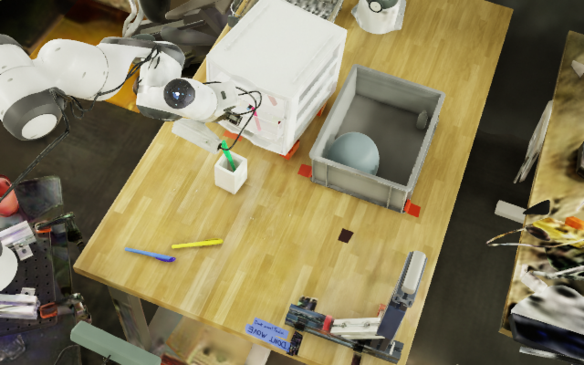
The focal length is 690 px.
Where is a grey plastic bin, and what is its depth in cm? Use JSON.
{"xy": [399, 107], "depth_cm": 218.7}
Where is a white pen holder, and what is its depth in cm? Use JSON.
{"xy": [224, 165], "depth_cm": 197.4}
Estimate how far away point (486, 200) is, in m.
2.942
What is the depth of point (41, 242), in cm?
183.0
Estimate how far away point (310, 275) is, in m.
1.851
